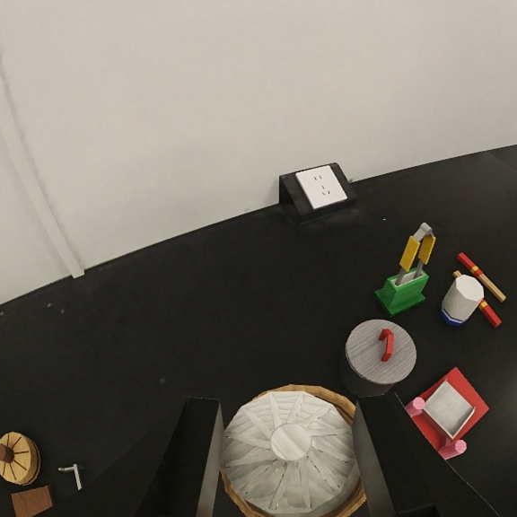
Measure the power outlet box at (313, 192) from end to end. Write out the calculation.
True span ≈ 16.3 cm
Edges: (278, 204), (348, 181)
Span in the image = √((348 - 278)² + (204 - 181)²) = 74 px
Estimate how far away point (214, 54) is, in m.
0.384
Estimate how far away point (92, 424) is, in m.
0.305
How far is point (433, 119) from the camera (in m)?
0.713
